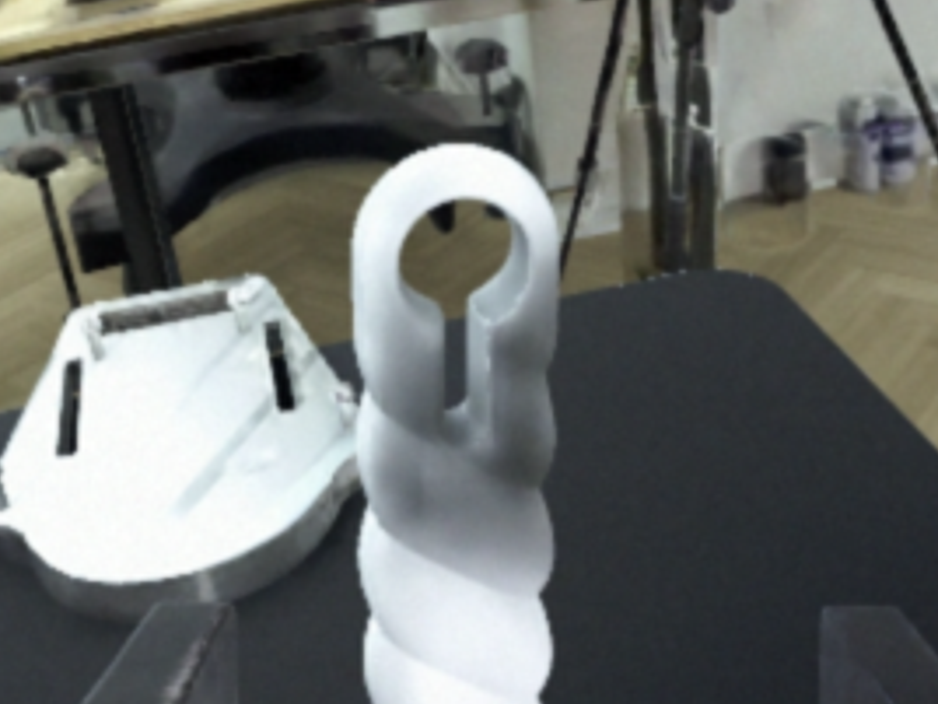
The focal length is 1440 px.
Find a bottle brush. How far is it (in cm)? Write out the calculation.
Position in the image: (428, 569)
Endpoints: (357, 464), (549, 464)
Apparent size = 549 - 357 = 192 px
Actual size ≈ 2.0 cm
Distance from the camera = focal length × actual size / apparent size = 1440 × 2.0 / 192 = 15.0 cm
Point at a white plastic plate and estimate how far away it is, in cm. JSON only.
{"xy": [239, 492], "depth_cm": 65.5}
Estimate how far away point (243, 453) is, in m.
0.68
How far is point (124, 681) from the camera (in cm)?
12.0
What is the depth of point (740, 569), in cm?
60.3
